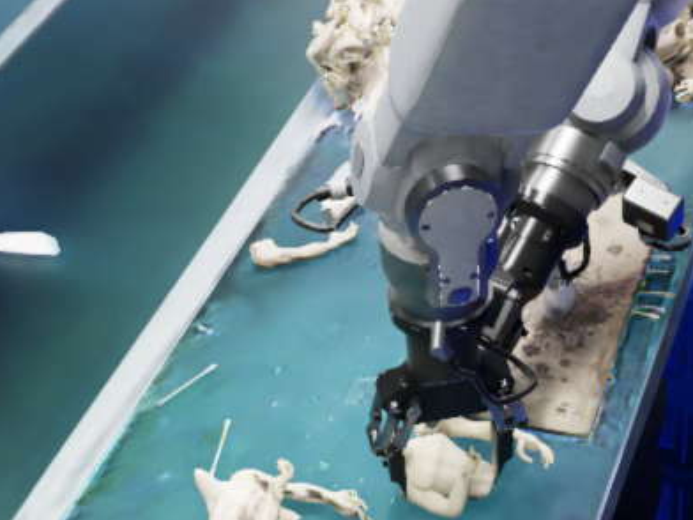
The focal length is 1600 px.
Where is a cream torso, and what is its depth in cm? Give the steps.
Pixel: (439, 457)
Opposite edges: (428, 510), (457, 447)
Span in pixels = sqrt((457 - 428)^2 + (510 - 447)^2) = 69 px
Physical span ≈ 5.3 cm
Distance from the camera = focal length * physical span / span in pixels = 1600 * 5.3 / 69 = 122.9 cm
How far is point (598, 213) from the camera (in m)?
1.423
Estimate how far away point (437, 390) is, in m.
1.099
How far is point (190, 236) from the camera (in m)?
1.527
